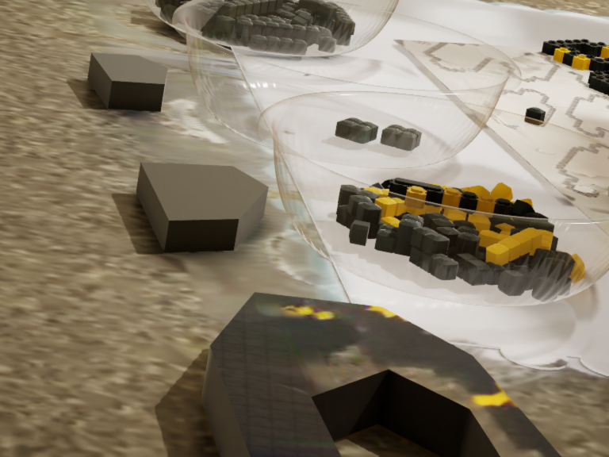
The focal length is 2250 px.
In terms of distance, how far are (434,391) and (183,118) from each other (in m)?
0.367

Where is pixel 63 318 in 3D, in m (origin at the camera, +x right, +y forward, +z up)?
(-0.085, 0.798, -0.032)

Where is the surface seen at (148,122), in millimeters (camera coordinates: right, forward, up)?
(-73, 1054, 50)

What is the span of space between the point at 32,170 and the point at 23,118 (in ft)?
0.253

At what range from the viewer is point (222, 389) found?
0.712m

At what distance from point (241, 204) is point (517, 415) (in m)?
0.220

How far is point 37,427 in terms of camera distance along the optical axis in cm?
70.5

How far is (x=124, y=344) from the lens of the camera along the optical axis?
784 mm

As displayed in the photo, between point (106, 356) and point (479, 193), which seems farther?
point (479, 193)

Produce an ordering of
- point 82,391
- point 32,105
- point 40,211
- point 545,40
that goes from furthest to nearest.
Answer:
point 545,40, point 32,105, point 40,211, point 82,391

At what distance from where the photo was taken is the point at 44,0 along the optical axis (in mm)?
1251

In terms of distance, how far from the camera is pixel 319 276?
2.910ft

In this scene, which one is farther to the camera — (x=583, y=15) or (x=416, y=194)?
(x=583, y=15)

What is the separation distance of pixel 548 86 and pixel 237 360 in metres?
0.548

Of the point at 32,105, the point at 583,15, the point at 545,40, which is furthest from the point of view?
the point at 583,15

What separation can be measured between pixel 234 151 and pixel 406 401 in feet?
1.020

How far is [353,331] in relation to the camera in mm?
775

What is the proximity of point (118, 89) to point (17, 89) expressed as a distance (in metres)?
0.049

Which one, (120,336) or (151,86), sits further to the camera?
(151,86)

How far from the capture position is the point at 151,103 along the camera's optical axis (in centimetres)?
107.0

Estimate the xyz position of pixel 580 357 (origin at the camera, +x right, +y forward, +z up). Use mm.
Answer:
(104, 849, -49)

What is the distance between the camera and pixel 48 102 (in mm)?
1057

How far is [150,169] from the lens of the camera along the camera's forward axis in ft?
3.073
